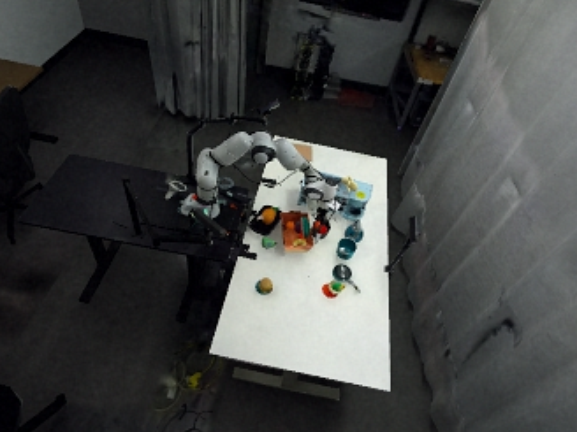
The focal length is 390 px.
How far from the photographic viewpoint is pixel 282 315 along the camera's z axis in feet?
6.846

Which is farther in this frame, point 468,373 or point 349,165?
point 349,165

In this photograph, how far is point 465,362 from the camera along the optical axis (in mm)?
2286

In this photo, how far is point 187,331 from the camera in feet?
8.988

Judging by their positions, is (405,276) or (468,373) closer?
(468,373)

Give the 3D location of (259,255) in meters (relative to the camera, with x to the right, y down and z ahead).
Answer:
(-0.173, 0.242, 2.330)

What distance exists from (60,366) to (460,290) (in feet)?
8.446

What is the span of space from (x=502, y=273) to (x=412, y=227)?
0.527 m

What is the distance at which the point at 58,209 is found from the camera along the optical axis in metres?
2.246

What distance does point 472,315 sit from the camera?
7.424 feet

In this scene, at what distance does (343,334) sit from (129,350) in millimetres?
1496

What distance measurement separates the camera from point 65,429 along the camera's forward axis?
2234 millimetres

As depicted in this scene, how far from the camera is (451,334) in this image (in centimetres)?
244.8

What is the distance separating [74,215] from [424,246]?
95.64 inches

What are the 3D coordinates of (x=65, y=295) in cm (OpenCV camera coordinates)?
(-161.0, 58.4, 278.7)

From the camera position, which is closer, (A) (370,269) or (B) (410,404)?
(A) (370,269)

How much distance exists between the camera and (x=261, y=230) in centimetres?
245.6
